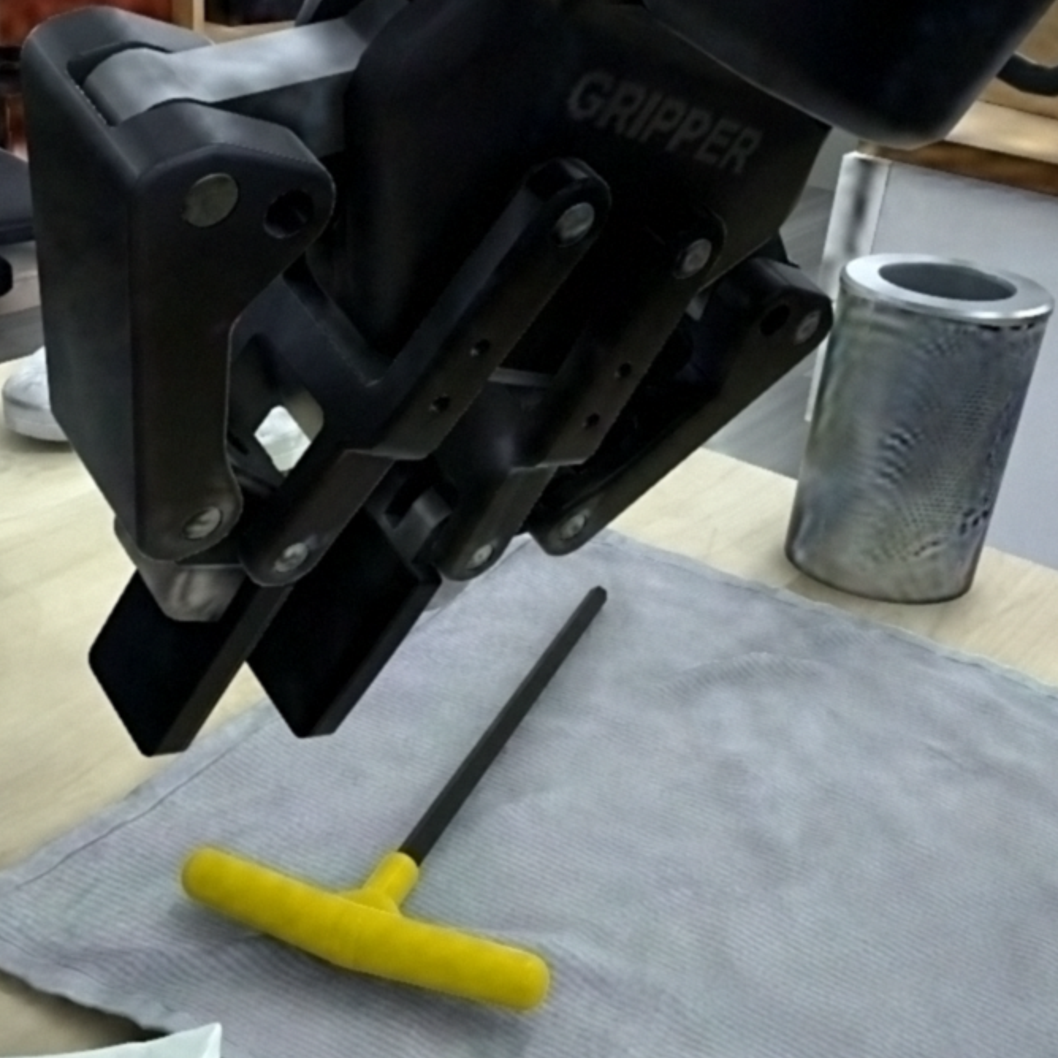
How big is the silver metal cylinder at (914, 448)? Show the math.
Physical size ≈ 17.2 cm
Opposite edges: (883, 601), (953, 258)
Size in the image = sqrt((953 - 883)^2 + (601 - 258)^2) = 350 px
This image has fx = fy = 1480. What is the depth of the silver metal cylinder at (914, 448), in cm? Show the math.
Distance from the camera = focal length * physical size / size in the image = 1480 * 17.2 / 350 = 72.7 cm
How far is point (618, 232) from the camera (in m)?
0.188
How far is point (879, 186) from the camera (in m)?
1.901
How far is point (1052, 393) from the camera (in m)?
1.853
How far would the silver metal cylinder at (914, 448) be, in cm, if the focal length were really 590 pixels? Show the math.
Distance from the camera = focal length * physical size / size in the image = 590 * 17.2 / 350 = 29.0 cm
